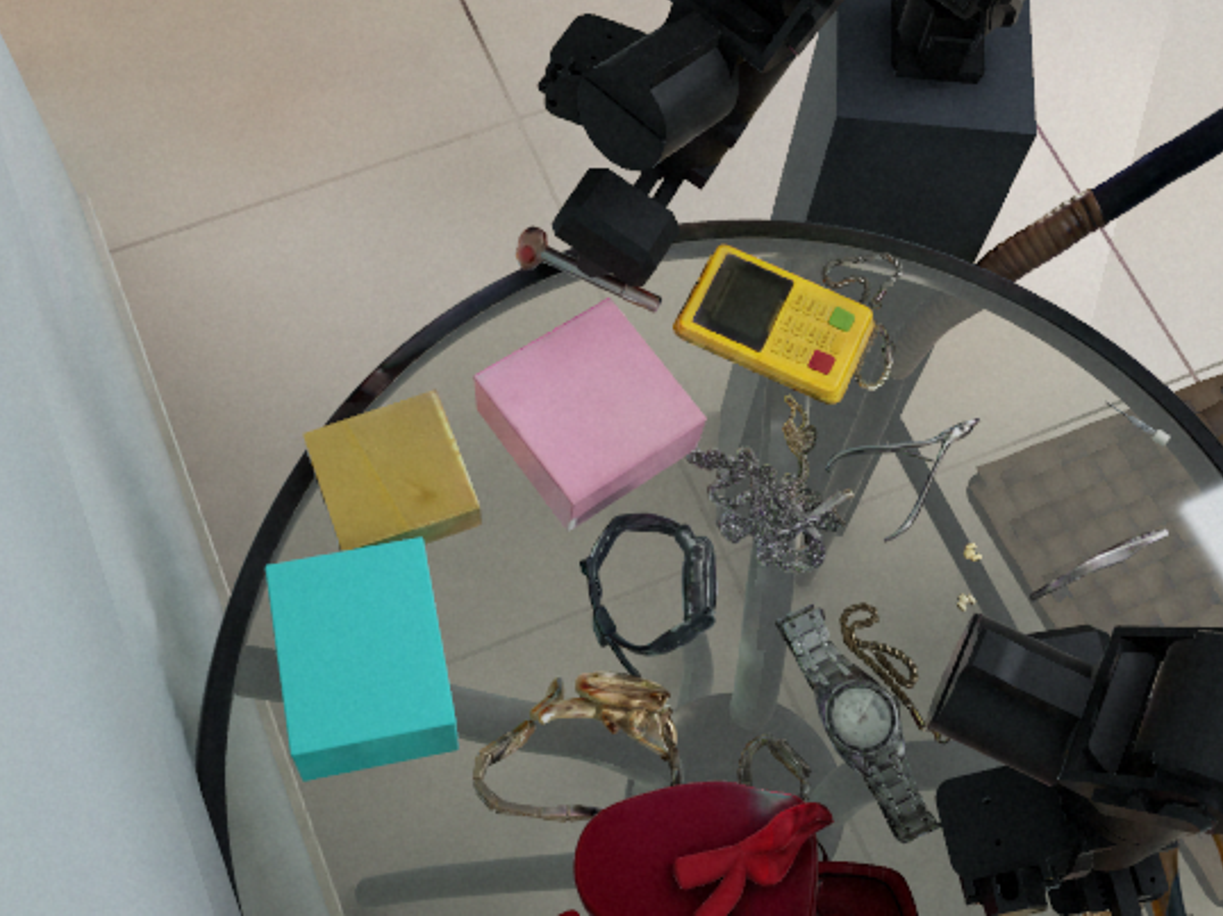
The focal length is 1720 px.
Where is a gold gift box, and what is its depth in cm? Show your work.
Pixel: (419, 476)
Edge pixels: (325, 502), (461, 456)
Size in the image = √((461 - 325)² + (502 - 456)²) = 144 px
True size ≈ 8.2 cm
Distance = focal length × true size / size in the image = 1720 × 8.2 / 144 = 97.9 cm
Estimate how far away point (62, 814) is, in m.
0.55
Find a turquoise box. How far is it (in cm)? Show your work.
Pixel: (342, 642)
Edge pixels: (339, 552), (378, 765)
Size in the image = √((378 - 339)² + (765 - 552)²) = 217 px
True size ≈ 11.9 cm
Distance = focal length × true size / size in the image = 1720 × 11.9 / 217 = 94.3 cm
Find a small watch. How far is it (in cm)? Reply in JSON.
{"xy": [794, 764], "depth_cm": 95.4}
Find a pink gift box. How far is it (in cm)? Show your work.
Pixel: (594, 446)
Edge pixels: (540, 336), (639, 486)
Size in the image = √((639 - 540)² + (486 - 336)²) = 180 px
True size ≈ 10.8 cm
Distance = focal length × true size / size in the image = 1720 × 10.8 / 180 = 103.2 cm
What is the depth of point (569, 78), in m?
0.93
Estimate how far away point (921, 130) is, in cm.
119.3
